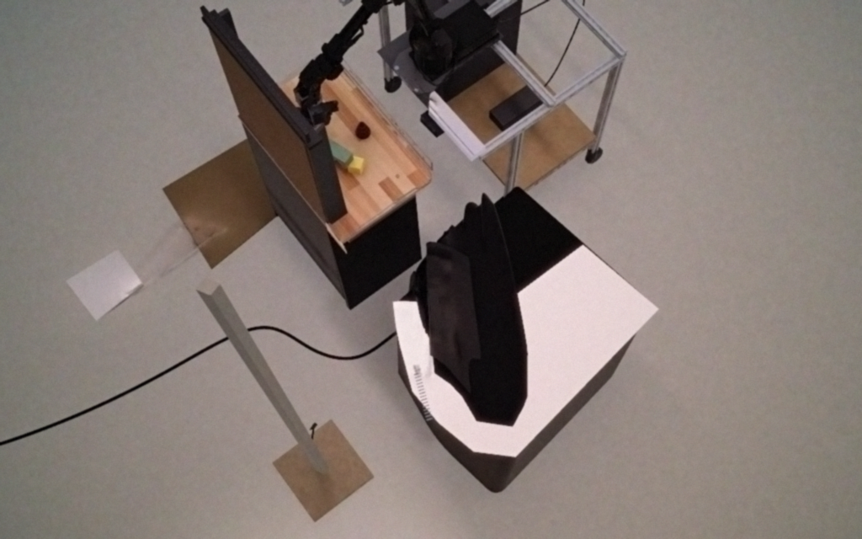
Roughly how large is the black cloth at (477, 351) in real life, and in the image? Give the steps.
Real size ≈ 42.8 cm
Opposite edges: (447, 230), (496, 424)
Size in the image = √((496 - 447)² + (424 - 230)²) = 200 px
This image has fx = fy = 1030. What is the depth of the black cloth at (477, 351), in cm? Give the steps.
Distance = focal length · real size / size in the image = 1030 · 42.8 / 200 = 220.4 cm
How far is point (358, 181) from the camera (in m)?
2.241
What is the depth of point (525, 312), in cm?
217.7
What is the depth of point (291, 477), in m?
2.528
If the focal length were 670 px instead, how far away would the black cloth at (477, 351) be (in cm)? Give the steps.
Distance = focal length · real size / size in the image = 670 · 42.8 / 200 = 143.4 cm
